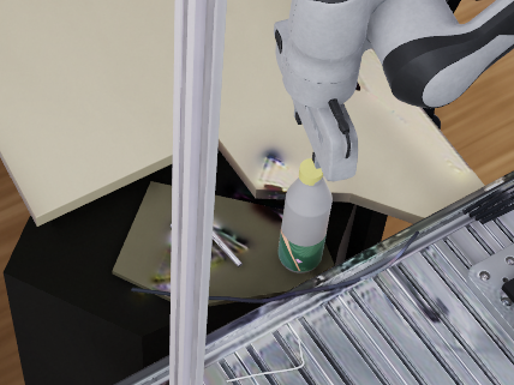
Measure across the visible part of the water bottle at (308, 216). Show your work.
True size: about 6.2 cm
Edge pixels: (283, 212), (328, 220)
Apparent size = sqrt((328 - 283)^2 + (220 - 212)^2) = 46 px
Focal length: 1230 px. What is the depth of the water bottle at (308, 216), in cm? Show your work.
Depth = focal length * true size / apparent size = 1230 * 6.2 / 46 = 165.8 cm
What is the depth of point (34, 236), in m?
1.763
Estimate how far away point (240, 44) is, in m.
1.924
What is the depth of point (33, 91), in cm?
184.6
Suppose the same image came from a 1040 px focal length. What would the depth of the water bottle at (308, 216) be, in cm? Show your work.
Depth = focal length * true size / apparent size = 1040 * 6.2 / 46 = 140.2 cm
